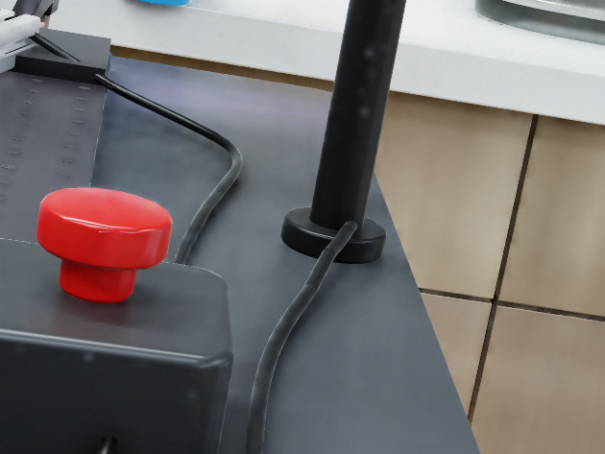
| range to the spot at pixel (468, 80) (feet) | 4.3 |
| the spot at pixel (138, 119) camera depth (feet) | 3.2 |
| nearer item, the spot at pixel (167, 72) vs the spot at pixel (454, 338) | spot at pixel (167, 72) |
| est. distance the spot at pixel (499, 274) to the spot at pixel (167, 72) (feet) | 1.4 |
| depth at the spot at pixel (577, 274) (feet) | 4.6 |
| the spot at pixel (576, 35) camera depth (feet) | 4.8 |
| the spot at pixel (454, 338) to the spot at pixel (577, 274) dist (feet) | 0.4 |
